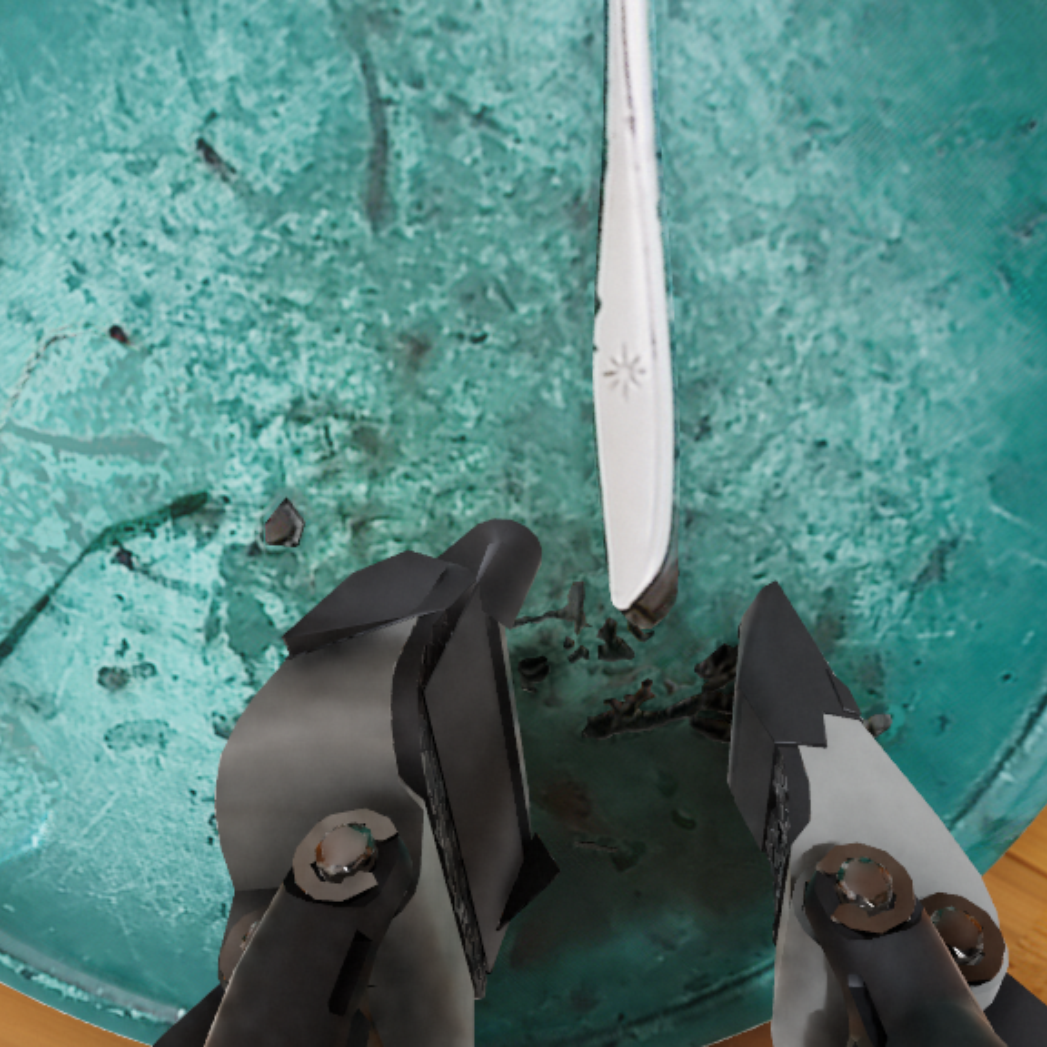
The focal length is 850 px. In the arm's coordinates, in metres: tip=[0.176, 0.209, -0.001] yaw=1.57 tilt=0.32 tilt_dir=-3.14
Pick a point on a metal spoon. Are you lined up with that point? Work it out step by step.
Metal spoon: at (629, 286)
Where the gripper would land: (636, 558)
Gap right in the picture ≈ 0.000 m
Gap up in the picture ≈ 0.050 m
Picture right, in the arm's axes = (cos(yaw), sin(yaw)) = (cos(1.57), sin(1.57)) = (0.001, 1.000)
Picture up, in the arm's axes = (-sin(yaw), cos(yaw)) = (-1.000, 0.001)
Move = gap right * picture right + gap up * picture up = 0.000 * (0.001, 1.000) + 0.050 * (-1.000, 0.001) = (-0.050, 0.000) m
Target = tip + move = (0.176, 0.209) + (-0.050, 0.000) = (0.126, 0.209) m
Distance to move = sqrt((-0.050)^2 + 0.000^2) = 0.050 m
Lined up (within 0.02 m)? 0.050 >= 0.02, so no
